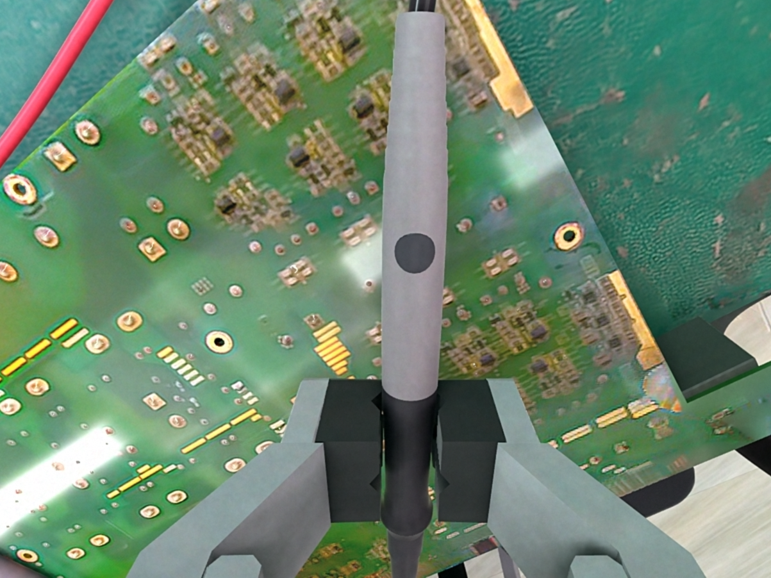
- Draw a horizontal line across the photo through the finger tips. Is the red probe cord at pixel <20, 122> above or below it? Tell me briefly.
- In the photo, the red probe cord at pixel <20, 122> is above the finger tips.
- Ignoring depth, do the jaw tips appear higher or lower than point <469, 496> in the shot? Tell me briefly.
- The jaw tips are higher in the shot.
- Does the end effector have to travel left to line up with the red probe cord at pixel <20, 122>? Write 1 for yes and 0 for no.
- 1
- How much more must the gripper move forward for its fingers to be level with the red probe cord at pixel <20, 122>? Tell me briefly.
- About 0.053m along the axis.
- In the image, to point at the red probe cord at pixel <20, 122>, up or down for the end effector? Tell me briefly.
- Up, in the camera frame.
